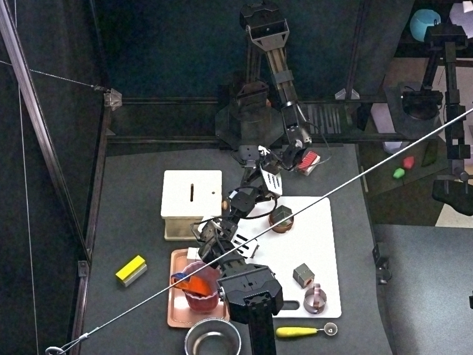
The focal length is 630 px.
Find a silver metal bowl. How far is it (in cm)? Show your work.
Position in the image: (201, 331)
Endpoints: (185, 336), (239, 336)
Span in the image = 239 - 185 = 54 px
Physical span ≈ 12.3 cm
Distance = focal length × physical span / span in the image = 630 × 12.3 / 54 = 143.5 cm
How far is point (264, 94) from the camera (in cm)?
178.3
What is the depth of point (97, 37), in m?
1.758
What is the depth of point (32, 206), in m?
1.182
